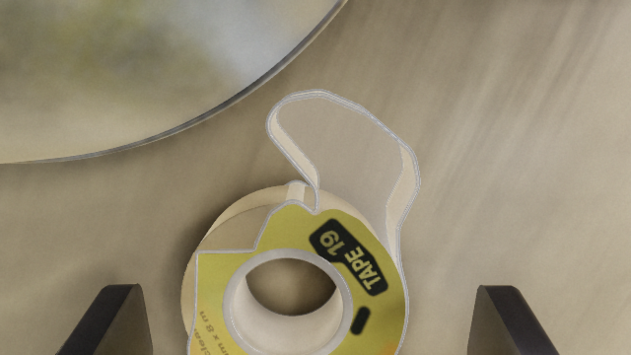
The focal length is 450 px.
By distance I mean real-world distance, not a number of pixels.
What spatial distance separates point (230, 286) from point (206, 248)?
0.033 feet

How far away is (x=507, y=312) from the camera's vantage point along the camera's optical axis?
0.262 feet

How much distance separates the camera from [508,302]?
0.270 ft

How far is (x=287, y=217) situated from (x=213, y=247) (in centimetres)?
1.8

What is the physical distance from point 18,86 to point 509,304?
0.264 ft

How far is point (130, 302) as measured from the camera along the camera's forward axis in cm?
8.5

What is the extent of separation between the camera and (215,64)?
0.052m

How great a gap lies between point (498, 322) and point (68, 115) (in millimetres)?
74

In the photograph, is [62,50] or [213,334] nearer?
[62,50]

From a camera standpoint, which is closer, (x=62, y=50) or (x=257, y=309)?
(x=62, y=50)

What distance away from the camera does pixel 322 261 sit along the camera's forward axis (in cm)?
9.9

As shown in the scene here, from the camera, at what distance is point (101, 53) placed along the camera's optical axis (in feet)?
0.111

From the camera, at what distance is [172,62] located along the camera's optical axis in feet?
0.143

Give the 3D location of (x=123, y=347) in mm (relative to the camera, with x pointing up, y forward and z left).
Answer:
(-31, 82, 35)

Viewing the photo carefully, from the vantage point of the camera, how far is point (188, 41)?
4.2 cm

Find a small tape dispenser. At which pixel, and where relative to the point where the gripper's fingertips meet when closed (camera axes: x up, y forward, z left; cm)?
[341, 142], offset (3.4, -0.6, -0.6)

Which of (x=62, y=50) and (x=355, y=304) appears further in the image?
(x=355, y=304)

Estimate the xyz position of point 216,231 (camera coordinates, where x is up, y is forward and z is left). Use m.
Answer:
(-0.012, 0.099, 0.022)
